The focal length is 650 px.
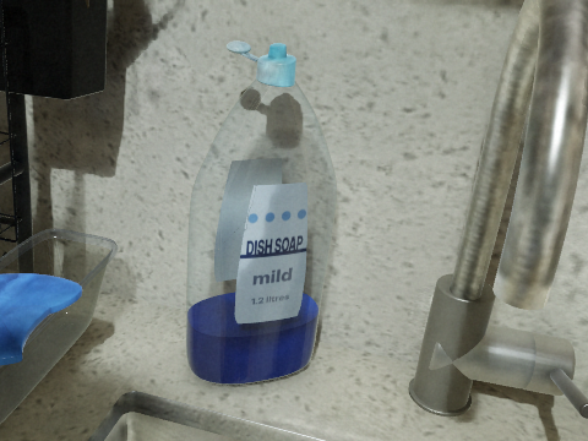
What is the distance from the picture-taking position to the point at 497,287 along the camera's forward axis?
30.4 centimetres

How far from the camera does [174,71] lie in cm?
56.3

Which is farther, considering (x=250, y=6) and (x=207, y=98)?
(x=207, y=98)

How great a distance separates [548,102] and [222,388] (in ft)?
1.228

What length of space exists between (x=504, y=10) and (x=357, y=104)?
0.428ft

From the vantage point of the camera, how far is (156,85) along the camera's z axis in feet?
1.877

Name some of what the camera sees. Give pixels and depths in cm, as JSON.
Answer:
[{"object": "blue sponge", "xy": [12, 310], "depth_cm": 46.7}, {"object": "black dish rack", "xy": [38, 36], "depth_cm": 46.9}, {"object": "faucet handle", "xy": [555, 369], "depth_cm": 52.1}, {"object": "dish soap bottle", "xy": [259, 330], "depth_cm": 53.9}]

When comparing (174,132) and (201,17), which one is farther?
(174,132)

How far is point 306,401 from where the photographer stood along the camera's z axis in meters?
0.554

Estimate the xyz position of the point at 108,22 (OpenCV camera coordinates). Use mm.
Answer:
(-160, -171, 560)

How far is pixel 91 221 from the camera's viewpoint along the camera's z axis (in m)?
0.643

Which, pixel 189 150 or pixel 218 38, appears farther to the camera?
pixel 189 150

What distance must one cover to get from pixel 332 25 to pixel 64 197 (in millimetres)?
314

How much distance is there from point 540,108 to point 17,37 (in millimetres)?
372

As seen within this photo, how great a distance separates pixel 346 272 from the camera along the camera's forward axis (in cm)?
60.1

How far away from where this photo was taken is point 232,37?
541 mm

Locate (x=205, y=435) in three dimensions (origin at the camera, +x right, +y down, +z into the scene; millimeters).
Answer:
(-76, 183, 555)

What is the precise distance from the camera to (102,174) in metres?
0.619
